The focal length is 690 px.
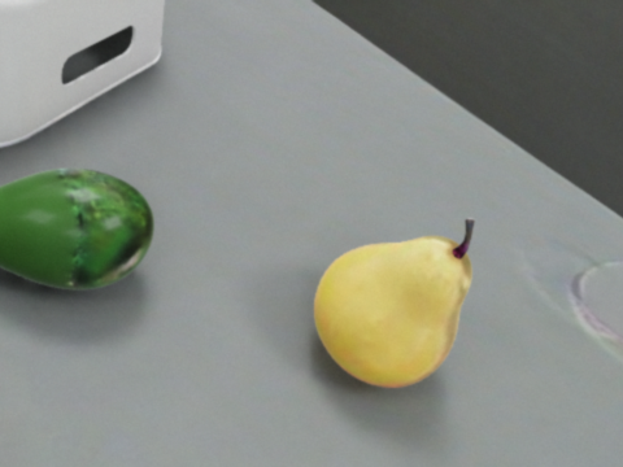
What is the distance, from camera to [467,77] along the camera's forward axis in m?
1.347

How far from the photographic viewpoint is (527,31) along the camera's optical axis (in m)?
1.243

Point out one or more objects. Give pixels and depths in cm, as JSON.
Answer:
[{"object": "yellow pear", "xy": [410, 289], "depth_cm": 32.5}, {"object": "green avocado", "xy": [29, 213], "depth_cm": 31.1}]

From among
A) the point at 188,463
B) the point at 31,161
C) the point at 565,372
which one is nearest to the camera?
the point at 188,463

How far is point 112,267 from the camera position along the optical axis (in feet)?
1.066

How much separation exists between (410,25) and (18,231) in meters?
1.193

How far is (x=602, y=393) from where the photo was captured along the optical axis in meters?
0.433

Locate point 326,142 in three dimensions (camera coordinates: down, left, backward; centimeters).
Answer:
(-6.9, -1.1, -52.0)

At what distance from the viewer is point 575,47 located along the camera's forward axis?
3.948ft

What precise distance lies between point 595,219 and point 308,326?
31.4 cm

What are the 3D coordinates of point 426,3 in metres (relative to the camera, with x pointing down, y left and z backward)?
(-0.449, -0.224, -1.340)

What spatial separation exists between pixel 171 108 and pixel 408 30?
100.2cm

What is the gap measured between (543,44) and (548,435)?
0.998m

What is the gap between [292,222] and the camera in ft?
1.457

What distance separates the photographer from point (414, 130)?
57.7 cm

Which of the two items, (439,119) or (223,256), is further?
(439,119)

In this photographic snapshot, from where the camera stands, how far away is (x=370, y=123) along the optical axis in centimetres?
56.0

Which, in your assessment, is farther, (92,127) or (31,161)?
(92,127)
